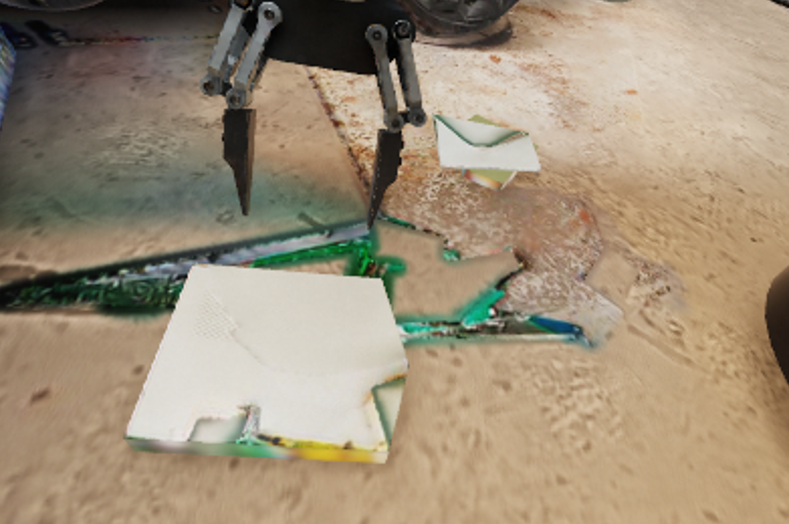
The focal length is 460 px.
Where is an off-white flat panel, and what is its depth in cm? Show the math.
Pixel: (348, 359)
Endpoints: (155, 356), (405, 377)
Span in pixels = sqrt((405 - 155)^2 + (377 - 356)^2) = 251 px
Physical span ≈ 16.6 cm
Depth = focal length * physical span / span in pixels = 460 * 16.6 / 251 = 30.4 cm
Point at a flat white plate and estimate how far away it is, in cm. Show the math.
Pixel: (509, 150)
Endpoints: (436, 139), (534, 150)
Span in pixels = sqrt((534 - 436)^2 + (150 - 139)^2) = 99 px
Physical span ≈ 12.0 cm
Depth = focal length * physical span / span in pixels = 460 * 12.0 / 99 = 55.8 cm
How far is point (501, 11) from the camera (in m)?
0.730
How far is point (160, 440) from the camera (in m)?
0.271
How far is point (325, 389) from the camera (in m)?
0.306
